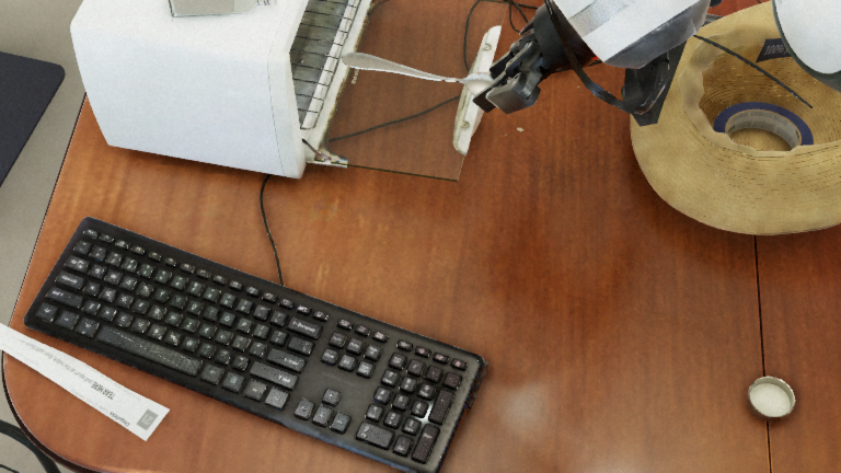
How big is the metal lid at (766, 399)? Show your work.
True span: about 4.8 cm
Edge pixels: (746, 399), (794, 399)
Span in the image = 794 - 746 = 48 px
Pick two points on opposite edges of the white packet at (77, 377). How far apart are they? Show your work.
True span: about 3.3 cm
Edge pixels: (70, 392), (86, 363)
Span in the image = sqrt((86 - 70)^2 + (392 - 363)^2) = 33 px
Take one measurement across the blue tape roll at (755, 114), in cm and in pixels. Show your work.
True span: about 10.0 cm
Edge pixels: (719, 112), (811, 132)
Span in the image = sqrt((811 - 719)^2 + (132 - 112)^2) = 94 px
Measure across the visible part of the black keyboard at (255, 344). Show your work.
True span: about 45.3 cm
Edge pixels: (51, 269), (462, 420)
Span in the image = sqrt((462 - 51)^2 + (420 - 269)^2) = 438 px
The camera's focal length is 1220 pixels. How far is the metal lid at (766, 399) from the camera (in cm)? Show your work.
Distance = focal length * true span / span in the image = 1220 * 4.8 / 48 = 122.0 cm
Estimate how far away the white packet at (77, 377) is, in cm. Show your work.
Distance = focal length * true span / span in the image = 1220 * 3.3 / 33 = 122.0 cm
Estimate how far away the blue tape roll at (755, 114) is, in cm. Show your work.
Distance = focal length * true span / span in the image = 1220 * 10.0 / 94 = 129.8 cm
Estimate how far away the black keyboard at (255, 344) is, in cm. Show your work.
Distance = focal length * true span / span in the image = 1220 * 45.3 / 438 = 126.2 cm
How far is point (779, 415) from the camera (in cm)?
117.0
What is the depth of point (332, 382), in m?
1.18
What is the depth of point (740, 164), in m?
1.23
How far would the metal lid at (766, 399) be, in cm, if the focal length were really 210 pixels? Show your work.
Distance = focal length * true span / span in the image = 210 * 4.8 / 48 = 21.0 cm
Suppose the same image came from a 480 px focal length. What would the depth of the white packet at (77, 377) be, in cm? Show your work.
Distance = focal length * true span / span in the image = 480 * 3.3 / 33 = 48.0 cm
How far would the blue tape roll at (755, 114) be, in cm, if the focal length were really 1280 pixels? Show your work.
Distance = focal length * true span / span in the image = 1280 * 10.0 / 94 = 136.2 cm
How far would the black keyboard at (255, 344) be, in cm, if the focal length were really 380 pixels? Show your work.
Distance = focal length * true span / span in the image = 380 * 45.3 / 438 = 39.3 cm
